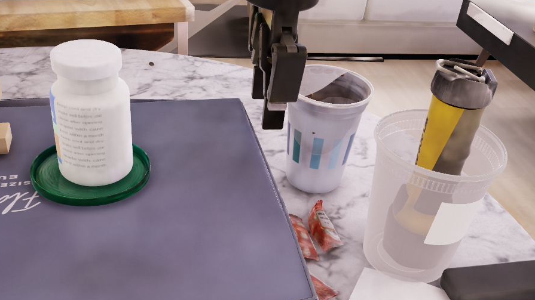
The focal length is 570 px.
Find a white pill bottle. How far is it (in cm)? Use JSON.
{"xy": [95, 147], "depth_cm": 40.5}
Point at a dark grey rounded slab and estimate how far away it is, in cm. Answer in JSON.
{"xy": [473, 281], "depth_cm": 53.3}
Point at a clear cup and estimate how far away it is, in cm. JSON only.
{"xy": [406, 247], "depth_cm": 52.0}
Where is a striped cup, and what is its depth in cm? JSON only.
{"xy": [299, 169], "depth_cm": 63.8}
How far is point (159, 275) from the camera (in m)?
0.362
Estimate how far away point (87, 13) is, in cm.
91.2
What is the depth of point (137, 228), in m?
0.396
